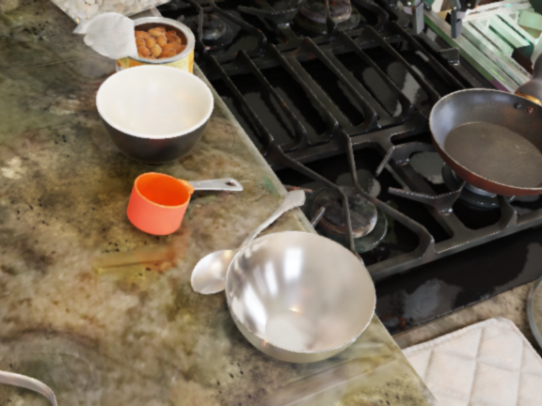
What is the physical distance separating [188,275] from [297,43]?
628 millimetres

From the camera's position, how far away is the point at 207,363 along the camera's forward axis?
618 mm

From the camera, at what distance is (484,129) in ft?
3.456

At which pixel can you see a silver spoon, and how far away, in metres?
(213,269), 0.681 metres

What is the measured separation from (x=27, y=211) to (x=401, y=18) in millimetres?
813

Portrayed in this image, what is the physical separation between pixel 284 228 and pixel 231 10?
2.228 ft

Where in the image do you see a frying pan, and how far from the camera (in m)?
(539, 148), 1.036 m

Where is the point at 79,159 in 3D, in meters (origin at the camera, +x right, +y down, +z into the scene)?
(-0.195, -0.045, 0.765)

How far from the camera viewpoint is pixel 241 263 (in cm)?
63.2

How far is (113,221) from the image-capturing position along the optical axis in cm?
71.2

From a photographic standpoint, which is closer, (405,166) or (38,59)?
(38,59)

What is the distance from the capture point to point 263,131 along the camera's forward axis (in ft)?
3.303

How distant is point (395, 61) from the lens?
125.4 cm

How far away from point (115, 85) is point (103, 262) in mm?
193

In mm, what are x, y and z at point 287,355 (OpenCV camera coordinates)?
(12, 115, 570)

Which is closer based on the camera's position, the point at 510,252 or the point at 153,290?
the point at 153,290

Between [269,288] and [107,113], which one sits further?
[107,113]

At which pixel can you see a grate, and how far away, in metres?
[440,202], 0.960 metres

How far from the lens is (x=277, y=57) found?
113.7cm

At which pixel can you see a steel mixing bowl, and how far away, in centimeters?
[294, 316], 65.9 centimeters

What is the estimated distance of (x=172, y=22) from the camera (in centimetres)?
84.6
